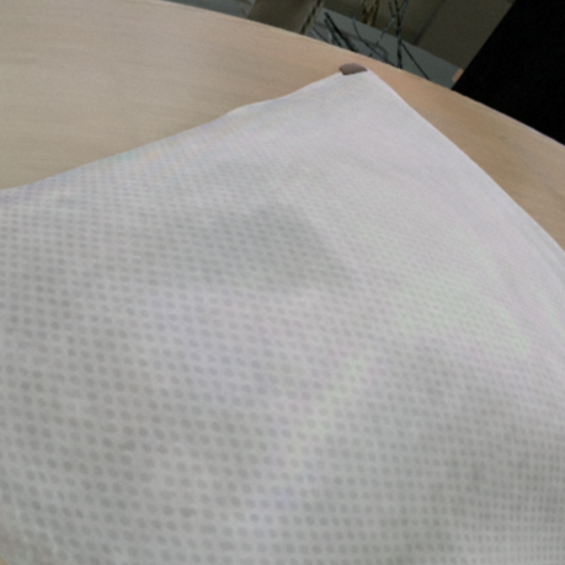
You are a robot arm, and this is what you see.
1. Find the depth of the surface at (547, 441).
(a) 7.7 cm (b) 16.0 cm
(b)
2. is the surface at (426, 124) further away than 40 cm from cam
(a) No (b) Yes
(a)
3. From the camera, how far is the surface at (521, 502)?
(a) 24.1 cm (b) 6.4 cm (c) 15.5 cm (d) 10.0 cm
(c)
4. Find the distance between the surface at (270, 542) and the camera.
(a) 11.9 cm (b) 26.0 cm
(a)
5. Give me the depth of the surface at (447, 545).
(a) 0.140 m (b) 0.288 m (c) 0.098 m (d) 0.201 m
(a)
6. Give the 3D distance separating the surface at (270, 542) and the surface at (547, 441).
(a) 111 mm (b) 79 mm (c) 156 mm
(a)
